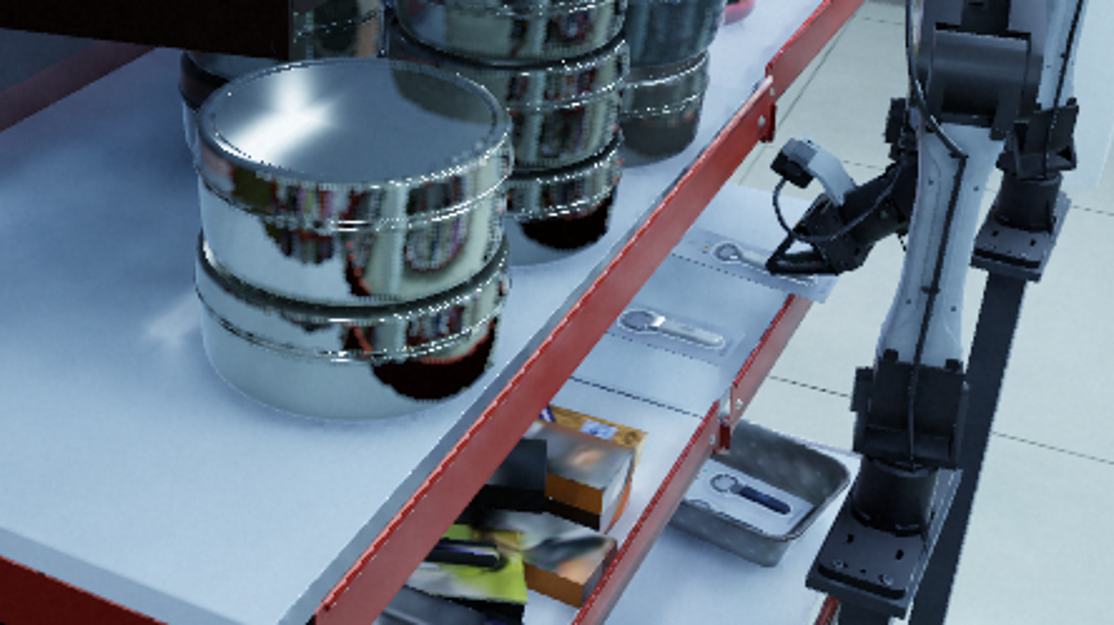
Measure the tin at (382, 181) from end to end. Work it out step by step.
Physical size ≈ 17.1 cm
Edge pixels: (198, 181), (508, 181)
Apparent size = 508 - 198 = 310 px
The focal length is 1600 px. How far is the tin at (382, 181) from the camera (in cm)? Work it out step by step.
Depth = focal length · physical size / apparent size = 1600 · 17.1 / 310 = 88.3 cm
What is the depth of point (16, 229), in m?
1.116
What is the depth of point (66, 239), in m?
1.104
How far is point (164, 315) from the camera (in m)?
1.017
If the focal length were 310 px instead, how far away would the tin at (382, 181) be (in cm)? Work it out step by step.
Depth = focal length · physical size / apparent size = 310 · 17.1 / 310 = 17.1 cm
